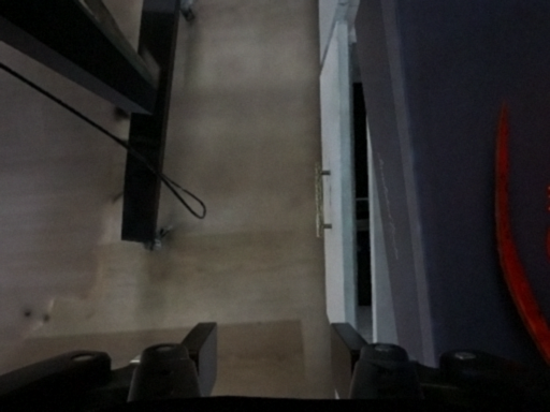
> Determine whether point (261, 91) is positioned farther from the camera than point (540, 222).
yes
> Give me the direct distance from the red hat located at (536, 324) to point (427, 215). Roughly is fine. Use a full sentence.
distance from the red hat located at (536, 324) to point (427, 215) is roughly 0.07 m
> the camera and the red hat located at (536, 324) more than 0.3 m apart?
no
> Give me the depth of point (63, 131). Roughly is fine. Use a full sentence.
In this image, the depth of point (63, 131) is roughly 0.91 m.
> Find the depth of point (102, 310). Roughly is fine. Use a full sentence.
From the lens, point (102, 310) is about 0.93 m away.
> Quick one: point (518, 394) or point (427, 215), which is farther out from the camera? Use a full sentence.
Depth comparison of point (427, 215) and point (518, 394): the farther is point (427, 215).
